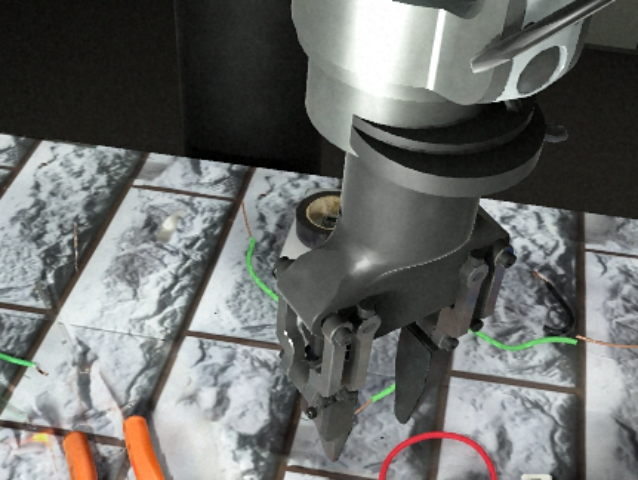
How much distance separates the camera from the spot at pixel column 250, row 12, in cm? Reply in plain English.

The distance from the camera to the spot at pixel column 250, row 12 is 83.1 centimetres.

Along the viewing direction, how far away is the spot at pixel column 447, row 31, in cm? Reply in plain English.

The camera is separated from the spot at pixel column 447, row 31 by 28.1 centimetres.

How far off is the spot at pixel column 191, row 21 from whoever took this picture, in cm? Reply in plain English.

Along the camera's viewing axis, the spot at pixel column 191, row 21 is 85.7 centimetres out.

